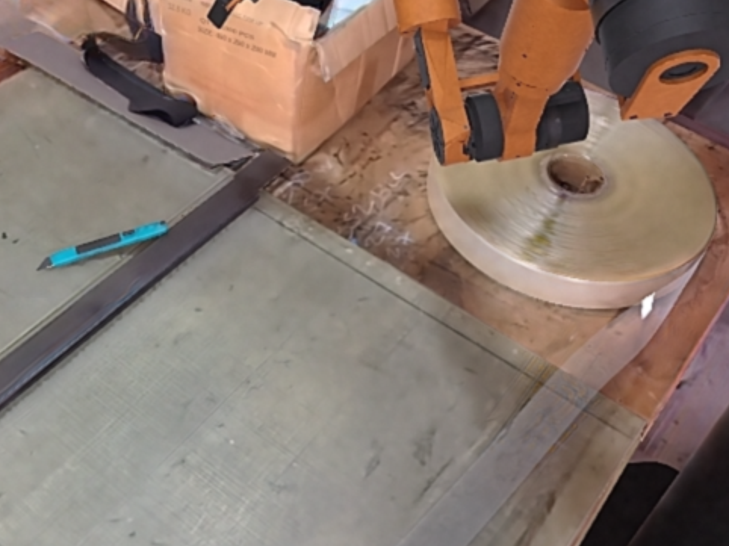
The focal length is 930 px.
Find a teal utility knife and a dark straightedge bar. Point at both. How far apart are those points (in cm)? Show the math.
Teal utility knife: pixel (71, 253), depth ≈ 116.3 cm
Dark straightedge bar: pixel (53, 344), depth ≈ 105.9 cm
Gap across the image ≈ 10.4 cm
Depth gap = 116.3 - 105.9 = 10.4 cm
Total distance = √(gap across the image² + depth gap²) = √(10.4² + 10.4²) = 14.7 cm
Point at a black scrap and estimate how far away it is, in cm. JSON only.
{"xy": [141, 100], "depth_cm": 138.8}
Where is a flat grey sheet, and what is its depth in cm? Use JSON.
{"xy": [68, 70], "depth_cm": 141.9}
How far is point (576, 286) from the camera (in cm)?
117.7
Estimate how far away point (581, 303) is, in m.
1.199
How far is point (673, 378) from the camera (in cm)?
114.2
